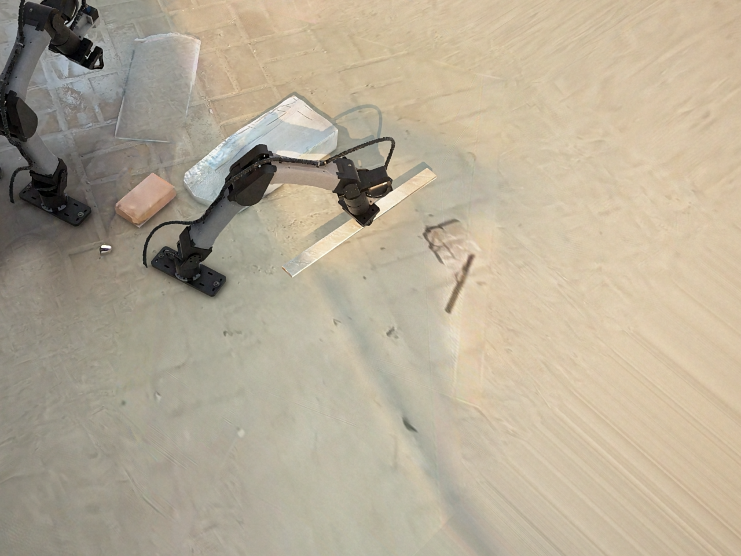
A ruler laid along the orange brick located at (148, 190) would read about 0.5 ft.
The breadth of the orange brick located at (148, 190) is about 0.3 ft.
